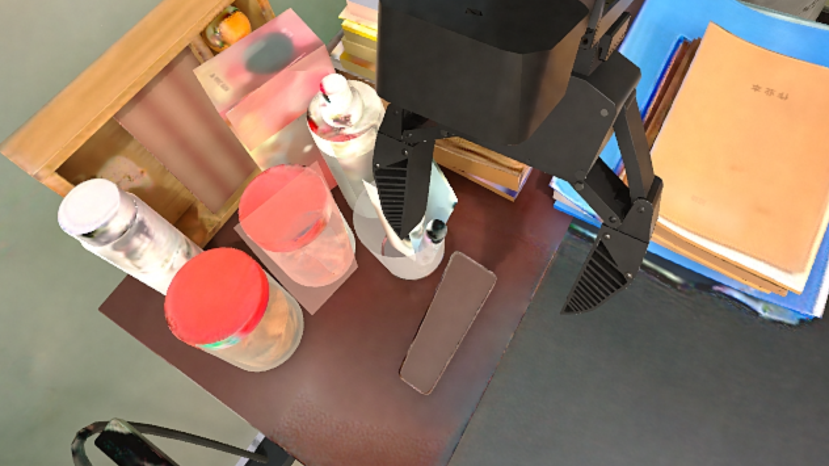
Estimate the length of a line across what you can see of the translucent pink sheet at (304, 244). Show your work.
Physical span: about 6.6 cm
Edge pixels: (271, 272), (340, 216)
Span in the image = sqrt((340 - 271)^2 + (272 - 216)^2) = 89 px
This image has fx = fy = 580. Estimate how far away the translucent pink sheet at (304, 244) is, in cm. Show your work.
Distance from the camera = focal length * physical span / span in the image = 580 * 6.6 / 89 = 43.0 cm
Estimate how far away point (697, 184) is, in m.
0.48
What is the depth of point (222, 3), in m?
0.44
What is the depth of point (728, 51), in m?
0.54
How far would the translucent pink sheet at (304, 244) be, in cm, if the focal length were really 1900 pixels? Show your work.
Distance from the camera = focal length * physical span / span in the image = 1900 * 6.6 / 89 = 140.9 cm
